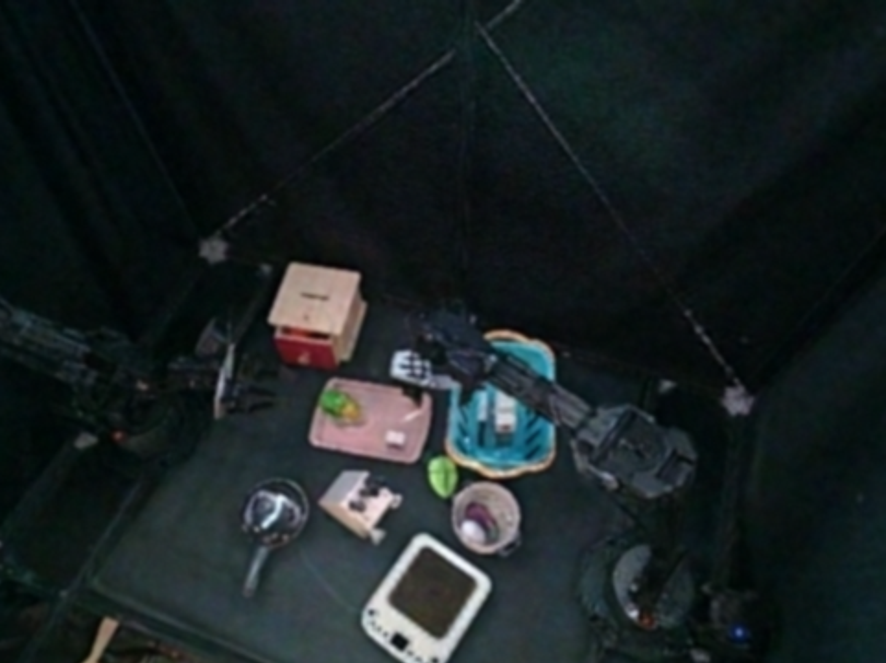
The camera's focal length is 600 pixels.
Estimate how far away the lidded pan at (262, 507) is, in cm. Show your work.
True span ≈ 11.8 cm
Edge pixels: (237, 513), (305, 513)
Apparent span = 305 − 237 = 68 px
Depth = focal length × true span ÷ apparent span = 600 × 11.8 ÷ 68 = 104.1 cm
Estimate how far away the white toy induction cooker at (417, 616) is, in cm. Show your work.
True span ≈ 17.9 cm
Edge pixels: (392, 652), (458, 558)
Apparent span = √((458 − 392)² + (652 − 558)²) = 115 px
Depth = focal length × true span ÷ apparent span = 600 × 17.9 ÷ 115 = 93.4 cm
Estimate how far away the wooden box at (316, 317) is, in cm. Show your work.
True span ≈ 19.6 cm
Edge pixels: (309, 364), (324, 269)
Apparent span = √((324 − 309)² + (364 − 269)²) = 96 px
Depth = focal length × true span ÷ apparent span = 600 × 19.6 ÷ 96 = 122.5 cm
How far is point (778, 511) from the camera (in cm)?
93.6
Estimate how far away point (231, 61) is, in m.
0.936
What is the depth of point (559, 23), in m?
0.720
